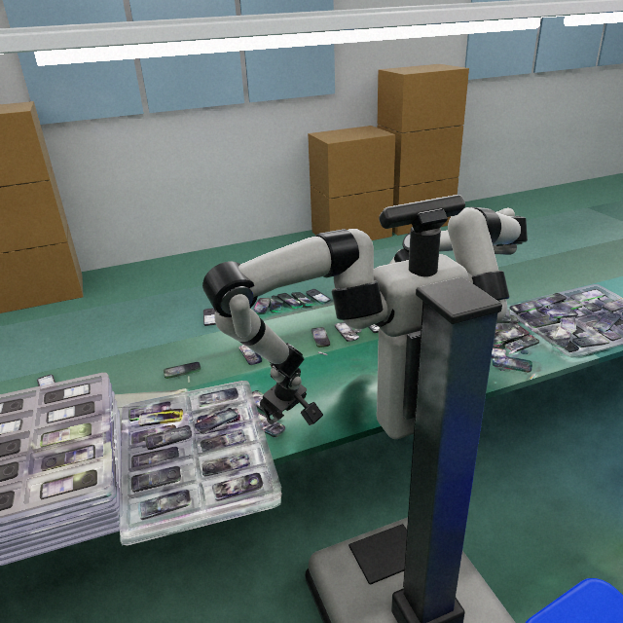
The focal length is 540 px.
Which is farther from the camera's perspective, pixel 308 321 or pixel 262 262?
pixel 308 321

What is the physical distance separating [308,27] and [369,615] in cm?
153.1

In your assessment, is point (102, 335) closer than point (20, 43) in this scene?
No

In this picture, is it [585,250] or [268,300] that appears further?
[585,250]

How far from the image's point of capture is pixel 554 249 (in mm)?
2381

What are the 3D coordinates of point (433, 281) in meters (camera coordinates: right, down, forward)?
(0.248, -0.060, 1.106)

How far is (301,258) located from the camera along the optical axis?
1012 millimetres

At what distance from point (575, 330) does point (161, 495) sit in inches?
53.09

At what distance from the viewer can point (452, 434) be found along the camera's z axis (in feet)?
3.662

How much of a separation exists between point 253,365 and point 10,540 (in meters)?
0.802

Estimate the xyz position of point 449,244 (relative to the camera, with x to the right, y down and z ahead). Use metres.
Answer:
(0.382, -0.185, 1.513)

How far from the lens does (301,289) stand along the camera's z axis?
7.059ft

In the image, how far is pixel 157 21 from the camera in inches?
57.30

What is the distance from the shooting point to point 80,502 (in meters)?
1.123

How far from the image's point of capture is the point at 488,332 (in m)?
1.017

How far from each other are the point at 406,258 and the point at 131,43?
90.9 cm

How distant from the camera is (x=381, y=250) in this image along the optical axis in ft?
8.029
